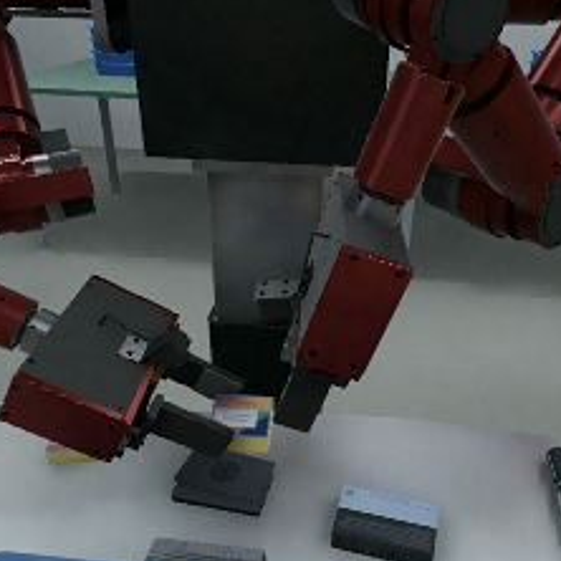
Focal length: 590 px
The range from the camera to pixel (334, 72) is 65.1 centimetres.
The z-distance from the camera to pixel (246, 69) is 66.2 centimetres.
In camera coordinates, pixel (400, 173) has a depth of 36.0 centimetres.
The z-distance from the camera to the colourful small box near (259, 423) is 48.0 centimetres.
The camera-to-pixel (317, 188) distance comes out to 73.2 centimetres.
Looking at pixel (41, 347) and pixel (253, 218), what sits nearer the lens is pixel (41, 347).
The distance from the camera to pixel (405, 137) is 35.0 centimetres.
